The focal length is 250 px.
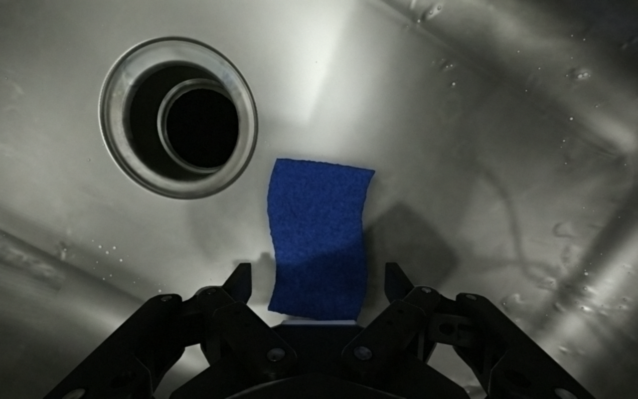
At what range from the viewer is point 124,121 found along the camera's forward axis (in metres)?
0.19

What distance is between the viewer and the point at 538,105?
0.577ft

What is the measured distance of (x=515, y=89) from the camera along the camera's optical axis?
174 mm

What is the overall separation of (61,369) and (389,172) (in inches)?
10.71

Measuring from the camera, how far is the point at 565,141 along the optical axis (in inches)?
7.10

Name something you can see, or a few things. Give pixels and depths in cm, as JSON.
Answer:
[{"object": "blue sponge", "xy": [304, 237], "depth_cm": 17.5}]

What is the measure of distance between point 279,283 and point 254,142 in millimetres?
108

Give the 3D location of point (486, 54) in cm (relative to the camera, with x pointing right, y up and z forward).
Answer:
(11.5, 10.0, 17.0)

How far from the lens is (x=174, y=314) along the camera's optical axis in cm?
10.4

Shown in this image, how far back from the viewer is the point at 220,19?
175mm

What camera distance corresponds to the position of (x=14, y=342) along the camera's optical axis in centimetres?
17.1

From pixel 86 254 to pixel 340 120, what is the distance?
22.4cm

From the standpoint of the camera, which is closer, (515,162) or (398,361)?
(398,361)

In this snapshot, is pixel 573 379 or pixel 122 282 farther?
pixel 122 282

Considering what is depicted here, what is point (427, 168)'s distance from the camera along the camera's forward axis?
18.7 cm

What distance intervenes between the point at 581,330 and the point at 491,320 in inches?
7.08

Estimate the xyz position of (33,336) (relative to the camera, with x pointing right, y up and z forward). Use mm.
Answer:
(-205, -98, 177)

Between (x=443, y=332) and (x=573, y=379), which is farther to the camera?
(x=443, y=332)
